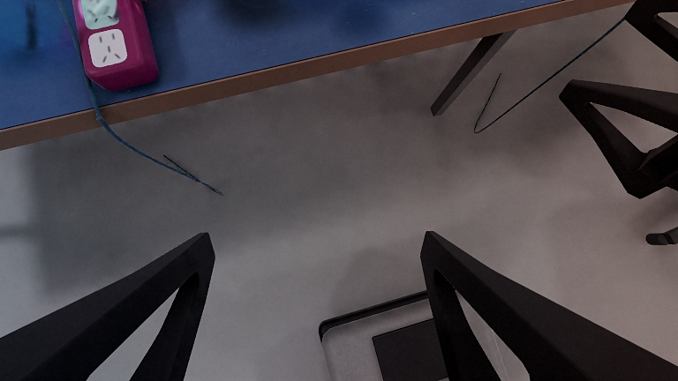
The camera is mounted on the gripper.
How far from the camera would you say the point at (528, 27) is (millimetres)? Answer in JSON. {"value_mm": 1217}
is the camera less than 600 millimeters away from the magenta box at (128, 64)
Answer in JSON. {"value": true}
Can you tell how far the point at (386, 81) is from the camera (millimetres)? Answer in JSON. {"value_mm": 1149}
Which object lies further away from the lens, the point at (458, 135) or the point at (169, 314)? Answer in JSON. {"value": "point at (458, 135)"}
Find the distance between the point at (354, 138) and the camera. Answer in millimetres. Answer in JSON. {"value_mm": 1102}
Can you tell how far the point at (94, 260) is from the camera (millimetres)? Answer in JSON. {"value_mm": 989}
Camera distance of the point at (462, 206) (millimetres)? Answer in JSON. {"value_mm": 1071}
